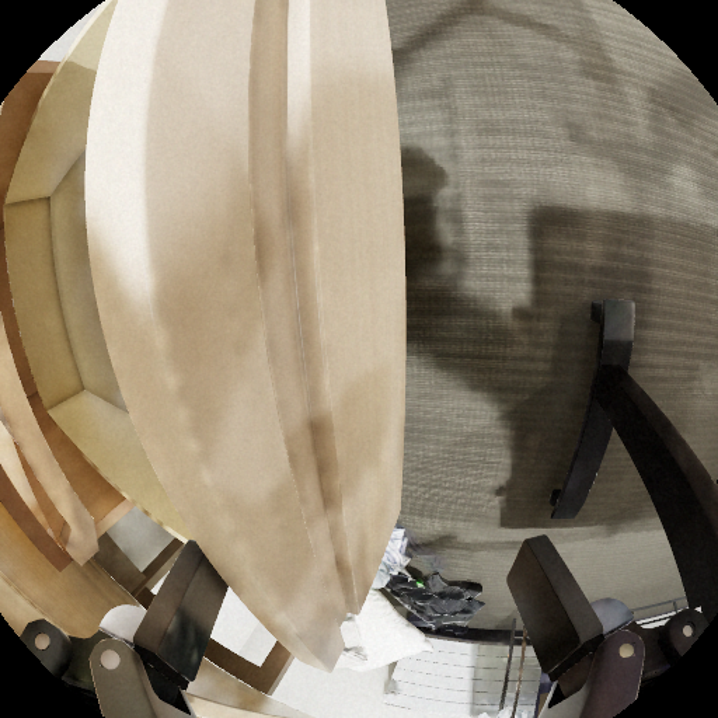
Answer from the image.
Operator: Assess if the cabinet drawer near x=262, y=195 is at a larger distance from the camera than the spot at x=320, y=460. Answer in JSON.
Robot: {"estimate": false}
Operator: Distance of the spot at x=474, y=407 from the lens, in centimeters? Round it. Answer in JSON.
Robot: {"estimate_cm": 72}
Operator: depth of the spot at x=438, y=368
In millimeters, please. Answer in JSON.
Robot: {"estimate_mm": 719}
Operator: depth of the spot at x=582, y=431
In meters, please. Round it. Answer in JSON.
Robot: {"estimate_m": 0.56}
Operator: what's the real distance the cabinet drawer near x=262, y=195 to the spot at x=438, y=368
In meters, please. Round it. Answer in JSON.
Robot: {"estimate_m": 0.70}
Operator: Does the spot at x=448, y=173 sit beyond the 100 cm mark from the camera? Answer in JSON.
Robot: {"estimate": false}
